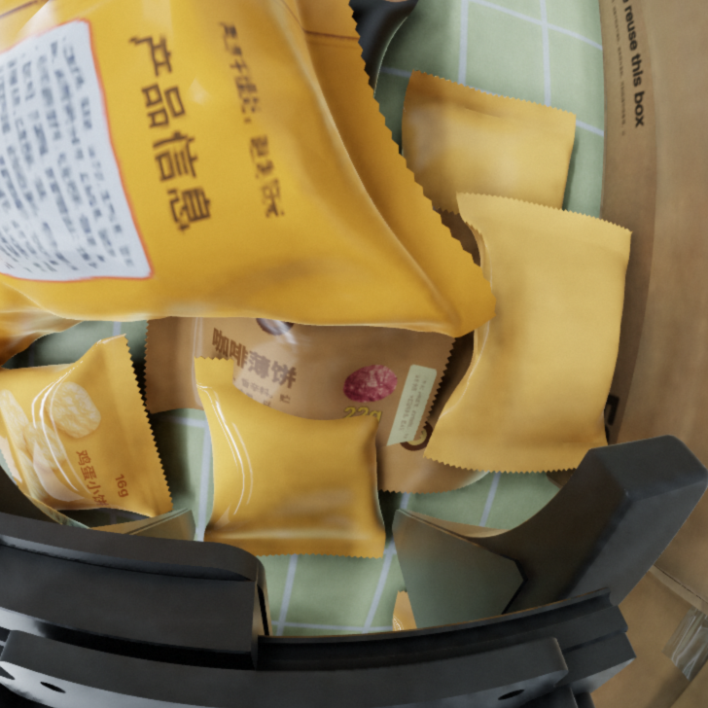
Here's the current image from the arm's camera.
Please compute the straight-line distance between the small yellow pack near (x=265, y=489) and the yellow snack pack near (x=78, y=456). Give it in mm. 67
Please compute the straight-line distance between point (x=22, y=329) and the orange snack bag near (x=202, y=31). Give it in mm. 117
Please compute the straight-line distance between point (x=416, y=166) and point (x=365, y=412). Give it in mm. 85
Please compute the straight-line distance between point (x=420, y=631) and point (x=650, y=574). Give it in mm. 162
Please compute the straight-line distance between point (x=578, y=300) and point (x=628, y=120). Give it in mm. 87
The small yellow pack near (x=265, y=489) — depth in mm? 138
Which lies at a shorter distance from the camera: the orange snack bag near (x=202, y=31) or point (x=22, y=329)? orange snack bag near (x=202, y=31)
